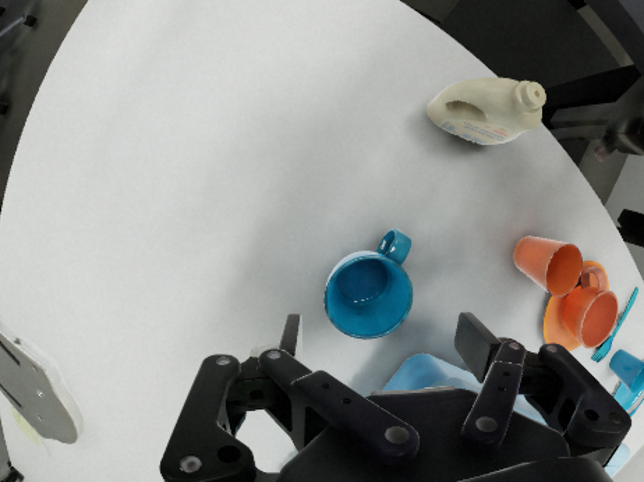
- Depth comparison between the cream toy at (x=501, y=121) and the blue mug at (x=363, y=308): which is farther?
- the blue mug
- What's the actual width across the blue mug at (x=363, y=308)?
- 0.055 meters
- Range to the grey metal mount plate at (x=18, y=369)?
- 0.260 meters
